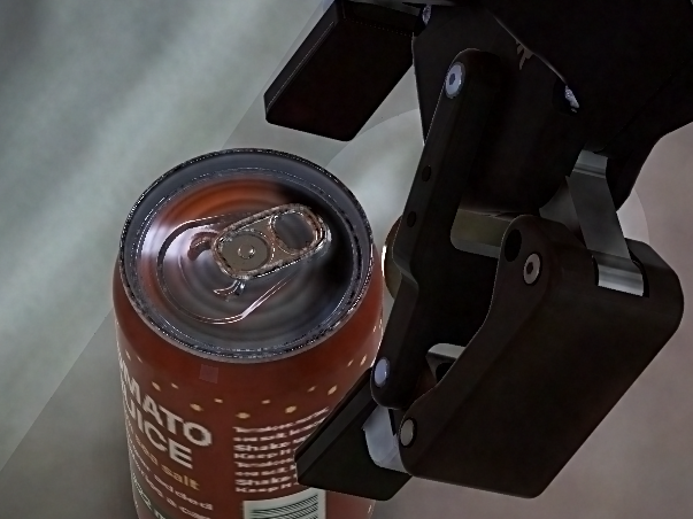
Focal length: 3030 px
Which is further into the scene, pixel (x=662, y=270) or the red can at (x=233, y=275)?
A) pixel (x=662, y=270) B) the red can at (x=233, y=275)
B) the red can at (x=233, y=275)
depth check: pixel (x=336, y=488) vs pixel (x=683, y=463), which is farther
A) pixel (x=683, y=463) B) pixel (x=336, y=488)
A) pixel (x=683, y=463)
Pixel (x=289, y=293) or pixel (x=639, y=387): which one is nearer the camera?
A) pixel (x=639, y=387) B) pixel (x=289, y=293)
B) pixel (x=289, y=293)
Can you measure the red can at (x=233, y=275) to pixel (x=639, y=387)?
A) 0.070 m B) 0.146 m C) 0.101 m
B) 0.146 m
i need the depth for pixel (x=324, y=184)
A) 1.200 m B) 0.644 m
B) 0.644 m
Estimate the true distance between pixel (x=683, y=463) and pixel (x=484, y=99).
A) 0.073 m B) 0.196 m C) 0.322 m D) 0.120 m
B) 0.196 m
